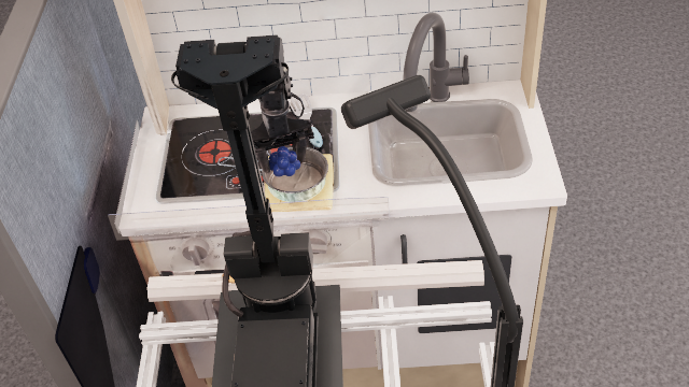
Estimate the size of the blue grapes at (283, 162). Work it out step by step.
Real span: about 4.5 cm
Edges: (270, 169), (297, 155)
Span in pixels = sqrt((297 - 270)^2 + (169 - 155)^2) = 30 px
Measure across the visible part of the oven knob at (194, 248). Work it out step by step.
Real span: about 4.2 cm
Edges: (184, 241), (205, 257)
Span in pixels = sqrt((205 - 184)^2 + (257 - 241)^2) = 26 px
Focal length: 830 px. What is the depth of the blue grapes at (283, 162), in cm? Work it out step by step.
Depth = focal length * real span / span in pixels = 830 * 4.5 / 30 = 124.5 cm
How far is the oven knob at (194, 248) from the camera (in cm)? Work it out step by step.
Depth = focal length * real span / span in pixels = 830 * 4.2 / 26 = 134.1 cm
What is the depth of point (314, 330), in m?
1.036
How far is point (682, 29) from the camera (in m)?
2.511
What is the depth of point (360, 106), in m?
0.798
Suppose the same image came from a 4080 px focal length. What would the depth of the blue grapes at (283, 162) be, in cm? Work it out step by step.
Depth = focal length * real span / span in pixels = 4080 * 4.5 / 30 = 612.0 cm
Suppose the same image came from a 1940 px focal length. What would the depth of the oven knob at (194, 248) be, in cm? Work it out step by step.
Depth = focal length * real span / span in pixels = 1940 * 4.2 / 26 = 313.4 cm
